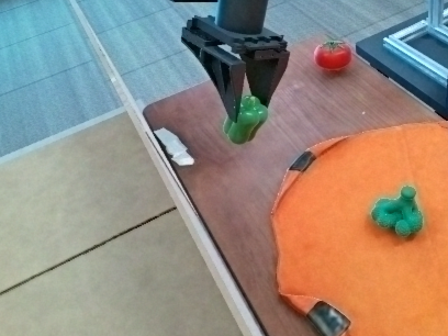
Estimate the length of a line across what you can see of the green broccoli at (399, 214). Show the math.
Actual span ≈ 4.9 cm
Edge pixels: (378, 225), (418, 205)
Span in pixels = √((418 - 378)² + (225 - 205)²) = 45 px
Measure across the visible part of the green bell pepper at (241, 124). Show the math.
Actual span ≈ 6.0 cm
Edge pixels: (229, 140), (260, 103)
Span in pixels = √((260 - 229)² + (140 - 103)²) = 48 px
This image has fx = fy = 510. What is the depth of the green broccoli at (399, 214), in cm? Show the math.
Depth = focal length × actual span / span in pixels = 510 × 4.9 / 45 = 55.5 cm
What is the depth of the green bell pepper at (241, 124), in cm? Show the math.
Depth = focal length × actual span / span in pixels = 510 × 6.0 / 48 = 63.8 cm
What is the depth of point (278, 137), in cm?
71.9
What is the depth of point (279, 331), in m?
0.50
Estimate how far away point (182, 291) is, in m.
0.56
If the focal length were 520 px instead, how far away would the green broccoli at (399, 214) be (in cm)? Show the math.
Depth = focal length × actual span / span in pixels = 520 × 4.9 / 45 = 56.6 cm
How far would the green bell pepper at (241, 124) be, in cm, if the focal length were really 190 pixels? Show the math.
Depth = focal length × actual span / span in pixels = 190 × 6.0 / 48 = 23.8 cm
